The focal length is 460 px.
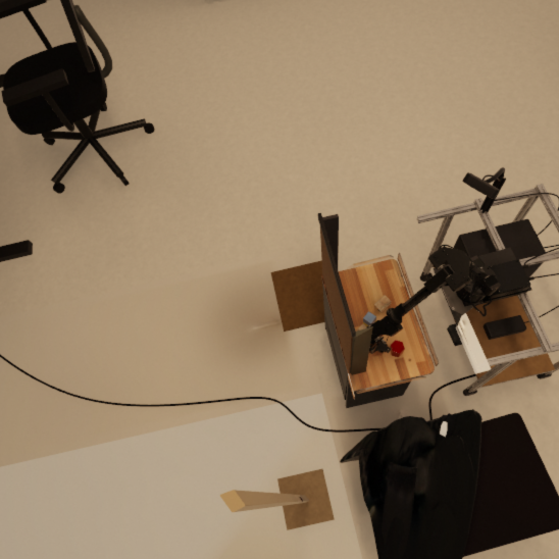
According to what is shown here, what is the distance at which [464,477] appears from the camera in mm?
1219

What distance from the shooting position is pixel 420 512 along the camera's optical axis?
119.3 centimetres

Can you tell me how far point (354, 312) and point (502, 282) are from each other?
44.1 cm

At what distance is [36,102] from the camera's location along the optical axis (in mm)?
2129

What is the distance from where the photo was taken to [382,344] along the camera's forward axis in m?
1.32

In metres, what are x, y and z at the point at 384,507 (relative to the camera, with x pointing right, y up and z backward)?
(0.279, -0.608, -1.211)

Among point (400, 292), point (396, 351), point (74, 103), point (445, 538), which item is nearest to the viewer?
point (445, 538)

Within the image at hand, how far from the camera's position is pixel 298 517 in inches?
66.91

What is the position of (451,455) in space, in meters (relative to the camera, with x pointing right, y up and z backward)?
(0.465, -0.475, -1.230)

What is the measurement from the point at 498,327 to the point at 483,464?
63.2 centimetres

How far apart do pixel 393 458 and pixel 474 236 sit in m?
0.82

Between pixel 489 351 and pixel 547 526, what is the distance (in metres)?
0.67

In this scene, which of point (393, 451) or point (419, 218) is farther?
point (419, 218)

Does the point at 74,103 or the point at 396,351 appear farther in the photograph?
the point at 74,103

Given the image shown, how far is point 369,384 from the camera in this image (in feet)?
4.49

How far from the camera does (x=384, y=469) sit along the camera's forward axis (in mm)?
1253

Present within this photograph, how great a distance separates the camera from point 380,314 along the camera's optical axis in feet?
4.78

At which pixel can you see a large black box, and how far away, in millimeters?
(511,498), 1216 millimeters
